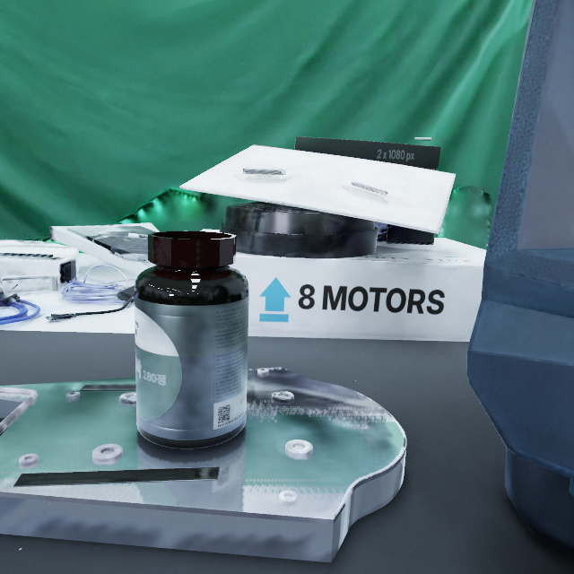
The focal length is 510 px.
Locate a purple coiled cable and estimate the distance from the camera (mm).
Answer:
[81,300], 787 mm

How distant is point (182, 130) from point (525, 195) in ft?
4.109

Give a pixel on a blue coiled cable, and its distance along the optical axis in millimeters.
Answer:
(13, 304), 750 millimeters

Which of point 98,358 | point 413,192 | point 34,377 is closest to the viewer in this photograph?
point 34,377

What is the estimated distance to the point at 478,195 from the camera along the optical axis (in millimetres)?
1377

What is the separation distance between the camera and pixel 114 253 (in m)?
0.935

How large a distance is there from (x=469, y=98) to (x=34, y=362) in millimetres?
1234

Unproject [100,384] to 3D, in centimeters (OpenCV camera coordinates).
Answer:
(-13.1, 6.8, 35.7)

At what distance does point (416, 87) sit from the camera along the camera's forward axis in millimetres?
1318

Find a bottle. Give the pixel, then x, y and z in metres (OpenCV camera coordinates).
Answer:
(195, 346), at (-0.047, 0.031, 0.262)

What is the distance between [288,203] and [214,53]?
0.918m

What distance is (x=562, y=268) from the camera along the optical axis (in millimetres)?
192

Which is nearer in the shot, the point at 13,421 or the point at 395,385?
the point at 13,421

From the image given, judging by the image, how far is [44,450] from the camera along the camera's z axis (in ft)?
0.878

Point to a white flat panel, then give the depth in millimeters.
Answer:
[387,203], 572 millimeters

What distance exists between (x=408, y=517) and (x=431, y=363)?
25.2cm

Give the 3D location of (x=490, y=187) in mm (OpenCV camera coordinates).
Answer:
(547, -267, 1369)

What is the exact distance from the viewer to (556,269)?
7.62 inches

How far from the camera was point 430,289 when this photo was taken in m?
0.569

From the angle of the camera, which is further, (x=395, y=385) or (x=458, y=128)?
(x=458, y=128)

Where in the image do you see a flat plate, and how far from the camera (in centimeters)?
(190,502), 22.9 centimeters

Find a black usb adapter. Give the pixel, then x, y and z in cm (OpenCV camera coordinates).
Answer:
(126, 296), at (-25.0, 1.5, 78.8)

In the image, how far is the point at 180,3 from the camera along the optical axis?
1.282 metres
